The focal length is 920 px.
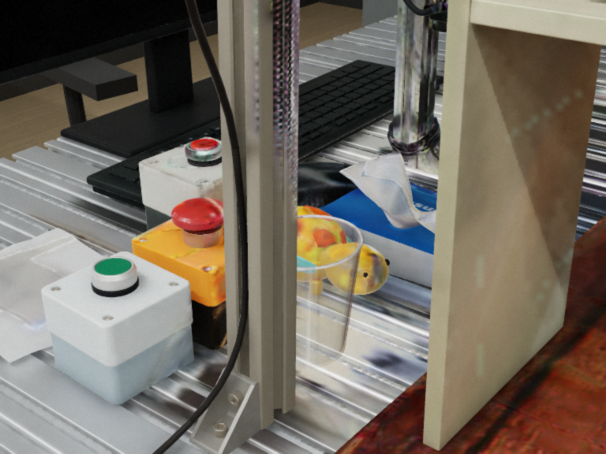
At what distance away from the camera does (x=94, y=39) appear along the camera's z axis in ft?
3.015

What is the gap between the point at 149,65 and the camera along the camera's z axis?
1026mm

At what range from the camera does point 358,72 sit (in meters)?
1.137

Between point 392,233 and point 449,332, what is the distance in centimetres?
21.3

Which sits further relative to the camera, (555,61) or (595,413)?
(595,413)

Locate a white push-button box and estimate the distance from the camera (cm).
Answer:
[114, 343], 56.7 cm

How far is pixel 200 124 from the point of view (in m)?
1.017

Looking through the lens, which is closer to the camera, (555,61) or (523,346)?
(555,61)

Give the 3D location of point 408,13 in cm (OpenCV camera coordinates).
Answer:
(9.9, -20.1, 86.7)

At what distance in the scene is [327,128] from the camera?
37.97 inches

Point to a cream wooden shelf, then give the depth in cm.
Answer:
(495, 216), 51.2 cm

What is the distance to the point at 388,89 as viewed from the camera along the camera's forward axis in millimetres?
1076

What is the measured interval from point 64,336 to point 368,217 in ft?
0.863

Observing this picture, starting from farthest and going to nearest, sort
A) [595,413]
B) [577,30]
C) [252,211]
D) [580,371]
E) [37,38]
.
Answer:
[37,38] → [580,371] → [595,413] → [252,211] → [577,30]

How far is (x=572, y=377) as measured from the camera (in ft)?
1.990

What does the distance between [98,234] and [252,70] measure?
1.251ft

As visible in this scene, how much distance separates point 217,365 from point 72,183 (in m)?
0.371

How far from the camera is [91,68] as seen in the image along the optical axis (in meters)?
1.425

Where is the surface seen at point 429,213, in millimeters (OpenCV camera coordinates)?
(98, -10, 715)
